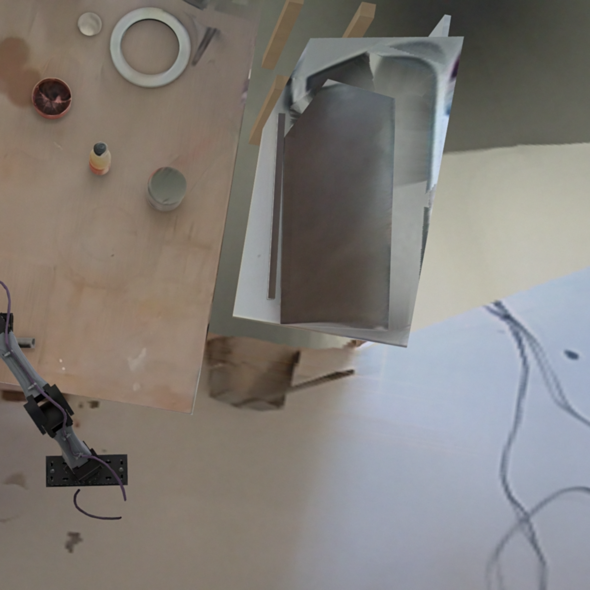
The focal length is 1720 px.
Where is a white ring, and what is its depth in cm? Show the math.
Pixel: (185, 52)
Edges: (110, 47), (190, 47)
Span in the image = 190 - 110 = 80 px
Physical span ~ 21.5 cm
Distance from the camera = focal length * physical span / span in the image = 1720 * 21.5 / 80 = 462.2 cm
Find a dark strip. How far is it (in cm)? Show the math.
Pixel: (279, 184)
Edges: (270, 300), (281, 113)
Span in the image = sqrt((281 - 270)**2 + (300 - 113)**2) = 187 px
Physical span ~ 50.8 cm
Distance from the camera = focal length * physical span / span in the image = 1720 * 50.8 / 187 = 467.3 cm
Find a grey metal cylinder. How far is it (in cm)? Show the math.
Pixel: (161, 183)
Edges: (147, 184), (185, 193)
Span in the image = sqrt((185 - 147)**2 + (193 - 184)**2) = 39 px
Physical span ~ 10.0 cm
Distance from the camera = focal length * physical span / span in the image = 1720 * 10.0 / 39 = 441.0 cm
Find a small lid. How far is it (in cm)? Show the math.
Pixel: (88, 25)
Edges: (89, 12), (89, 36)
Span in the image = 36 - 12 = 24 px
Physical span ~ 6.5 cm
Distance from the camera = focal length * physical span / span in the image = 1720 * 6.5 / 24 = 465.8 cm
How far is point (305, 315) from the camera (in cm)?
459.2
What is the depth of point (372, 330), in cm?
462.4
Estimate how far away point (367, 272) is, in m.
4.608
